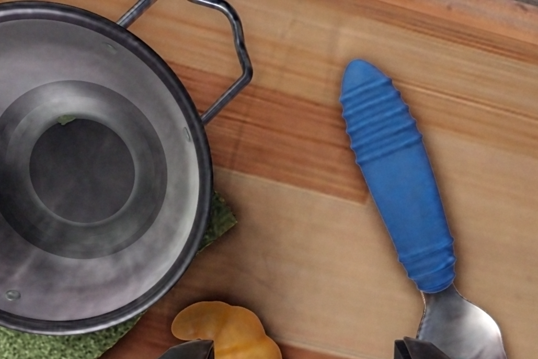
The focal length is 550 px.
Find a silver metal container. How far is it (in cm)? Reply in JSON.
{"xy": [115, 250], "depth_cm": 19.1}
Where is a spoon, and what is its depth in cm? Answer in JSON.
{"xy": [394, 127], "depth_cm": 18.1}
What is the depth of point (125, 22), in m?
0.153
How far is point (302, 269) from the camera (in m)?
0.208
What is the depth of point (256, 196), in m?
0.201
